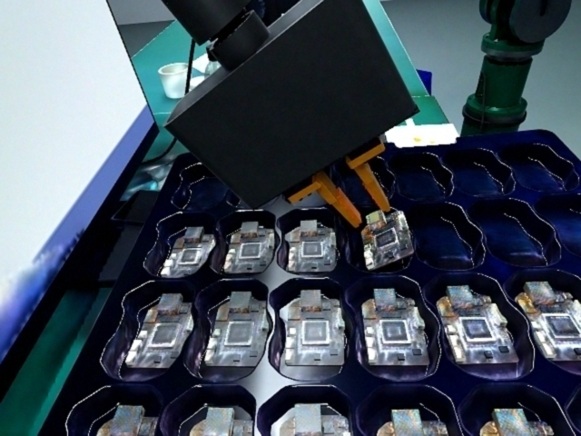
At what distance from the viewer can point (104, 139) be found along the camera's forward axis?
54.6 centimetres

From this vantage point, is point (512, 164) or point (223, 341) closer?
point (223, 341)

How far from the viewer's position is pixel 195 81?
91.6cm

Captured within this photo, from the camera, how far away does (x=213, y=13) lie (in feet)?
0.677

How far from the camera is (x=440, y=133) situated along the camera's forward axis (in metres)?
0.742

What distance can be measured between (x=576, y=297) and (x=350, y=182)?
8.16 inches

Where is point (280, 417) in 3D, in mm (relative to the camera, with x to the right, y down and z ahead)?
(-6, 115, 219)

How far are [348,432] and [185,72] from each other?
0.967 meters

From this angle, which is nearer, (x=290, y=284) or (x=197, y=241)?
(x=290, y=284)

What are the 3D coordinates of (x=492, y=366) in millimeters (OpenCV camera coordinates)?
(122, 90, 231)

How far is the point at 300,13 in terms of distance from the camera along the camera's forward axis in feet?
0.706

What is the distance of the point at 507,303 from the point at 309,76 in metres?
0.190

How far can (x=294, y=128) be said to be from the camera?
0.246 m

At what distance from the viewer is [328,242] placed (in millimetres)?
324

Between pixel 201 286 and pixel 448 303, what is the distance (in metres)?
0.175

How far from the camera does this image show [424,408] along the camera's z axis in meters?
0.217

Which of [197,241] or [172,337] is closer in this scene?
[172,337]
